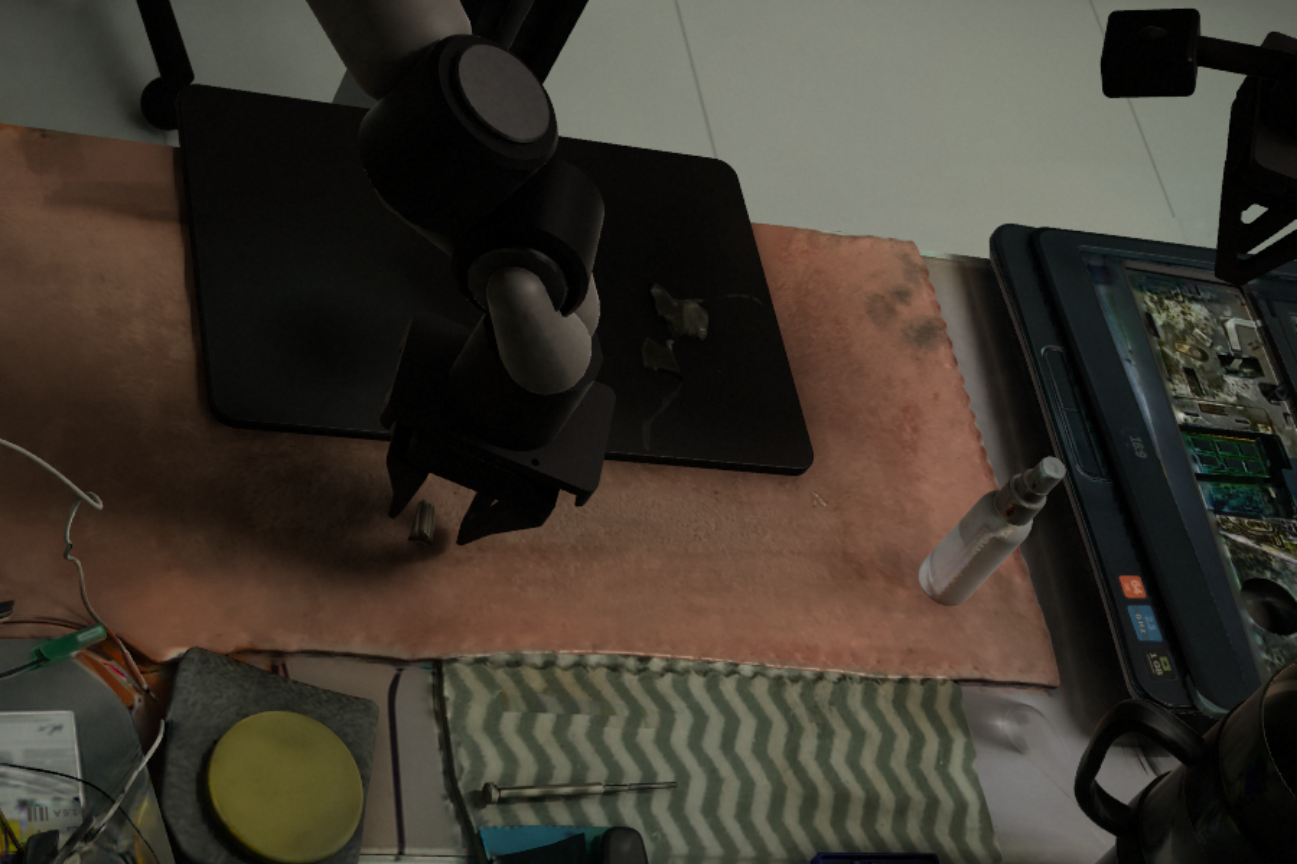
Using depth, how far is the dark laptop at (1202, 665) from the small spray bottle at (974, 545)?
Answer: 0.5 ft
Which is farther out, the dark laptop at (1202, 665) or the round yellow sponge at (266, 778)?
Answer: the dark laptop
Is the round yellow sponge at (266, 778)'s width under 0.1 ft? (Y/N)
Answer: N
